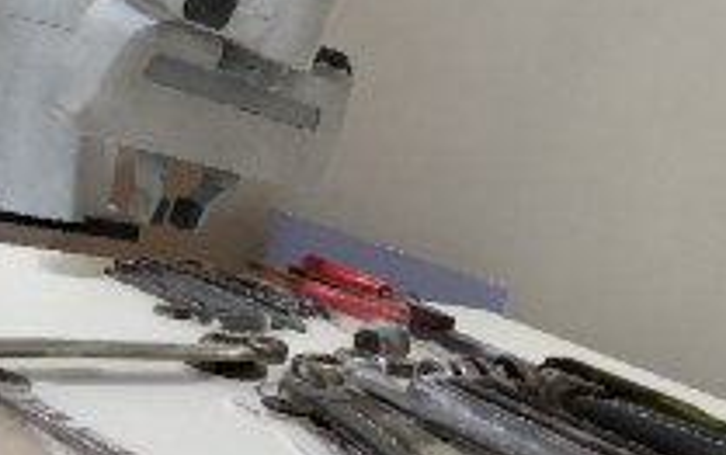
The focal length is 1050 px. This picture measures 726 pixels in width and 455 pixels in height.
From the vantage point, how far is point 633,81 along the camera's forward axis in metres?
0.870

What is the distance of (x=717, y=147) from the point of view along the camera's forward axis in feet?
2.635

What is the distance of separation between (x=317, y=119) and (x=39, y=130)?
227mm

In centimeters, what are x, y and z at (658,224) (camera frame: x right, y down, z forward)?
(22.5, -0.2, 83.2)

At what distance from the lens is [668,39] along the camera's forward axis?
85.0 centimetres

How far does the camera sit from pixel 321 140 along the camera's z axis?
677mm

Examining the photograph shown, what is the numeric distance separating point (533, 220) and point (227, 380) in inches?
21.05

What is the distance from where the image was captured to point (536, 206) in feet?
3.051

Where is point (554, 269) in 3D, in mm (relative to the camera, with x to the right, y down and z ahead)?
(159, 36, 905)

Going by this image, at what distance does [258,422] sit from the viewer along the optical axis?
0.391 metres

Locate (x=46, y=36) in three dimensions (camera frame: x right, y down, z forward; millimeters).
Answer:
(-232, -140, 752)

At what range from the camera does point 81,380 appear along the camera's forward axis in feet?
1.264

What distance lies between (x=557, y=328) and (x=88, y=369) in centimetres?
56.0

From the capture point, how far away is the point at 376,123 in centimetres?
111.9

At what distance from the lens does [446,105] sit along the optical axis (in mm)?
1039
